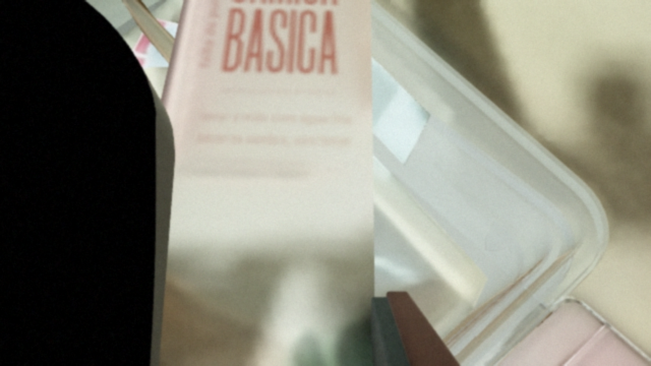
- Tell me if point (x=421, y=117) is beyond 0.6 meters from the camera. (yes/no)
- no
- How far off is the clear bin @ (x=449, y=344) from whoever took this picture?
- 0.279 meters
- How much is the distance from the clear bin @ (x=449, y=344) to point (x=270, y=139)?
- 0.164 meters
- What's the distance to point (x=270, y=139) from the camera position?
- 0.151 meters
- How far is point (x=48, y=330) located from point (x=421, y=117)?
- 0.333 meters
- is point (x=590, y=359) closer than 0.59 meters to the camera
(yes/no)
- yes
